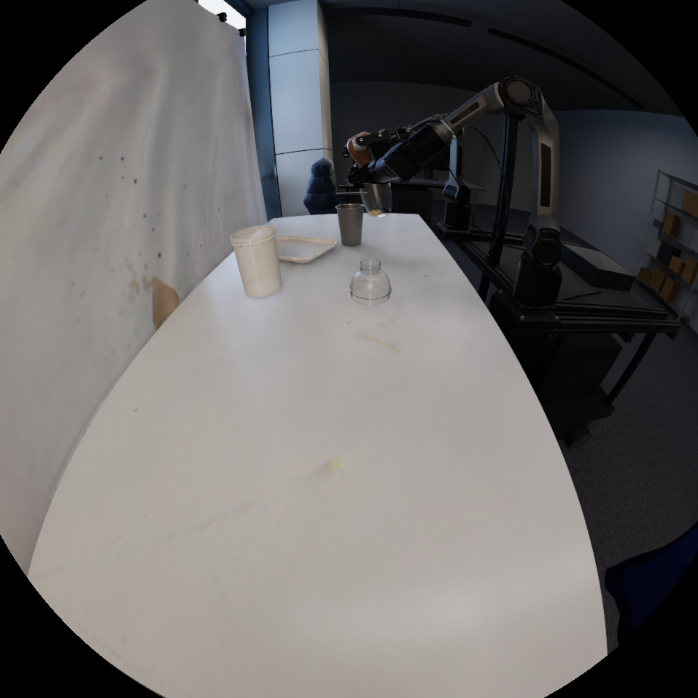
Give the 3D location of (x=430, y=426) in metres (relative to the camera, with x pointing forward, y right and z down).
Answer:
(0.319, 0.099, 0.095)

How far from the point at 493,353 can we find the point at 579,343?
676 millimetres

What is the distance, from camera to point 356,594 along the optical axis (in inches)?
6.99

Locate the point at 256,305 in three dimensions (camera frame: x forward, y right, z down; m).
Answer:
(0.561, -0.197, -0.092)

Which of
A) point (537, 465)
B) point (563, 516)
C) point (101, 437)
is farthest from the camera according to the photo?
point (101, 437)

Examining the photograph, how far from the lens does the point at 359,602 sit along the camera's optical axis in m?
0.172

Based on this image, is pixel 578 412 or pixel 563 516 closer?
pixel 563 516

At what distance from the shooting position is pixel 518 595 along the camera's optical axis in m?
0.150

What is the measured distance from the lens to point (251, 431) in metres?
0.323

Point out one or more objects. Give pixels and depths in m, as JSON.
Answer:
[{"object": "clear dome cap", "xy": [373, 292], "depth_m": 0.519}, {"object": "silver metal cup", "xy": [349, 225], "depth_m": 0.762}, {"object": "white tray", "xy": [300, 250], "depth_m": 0.801}, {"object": "frosted plastic cup", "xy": [250, 255], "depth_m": 0.515}]

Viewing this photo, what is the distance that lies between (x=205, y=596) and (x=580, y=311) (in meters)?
0.885

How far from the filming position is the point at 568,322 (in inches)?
18.37

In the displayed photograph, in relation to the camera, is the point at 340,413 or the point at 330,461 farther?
the point at 340,413

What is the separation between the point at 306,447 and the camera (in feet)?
1.001

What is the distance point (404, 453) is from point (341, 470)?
7.3cm

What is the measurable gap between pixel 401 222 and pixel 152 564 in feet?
4.044

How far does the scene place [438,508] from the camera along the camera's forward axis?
239 mm

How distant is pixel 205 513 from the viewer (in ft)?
0.773
